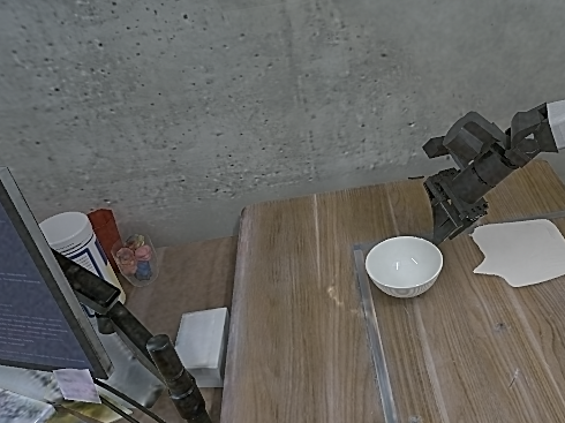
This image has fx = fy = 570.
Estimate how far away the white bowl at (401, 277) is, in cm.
103.5
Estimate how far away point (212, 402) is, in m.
1.020
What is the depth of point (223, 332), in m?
1.076
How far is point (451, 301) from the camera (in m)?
1.029
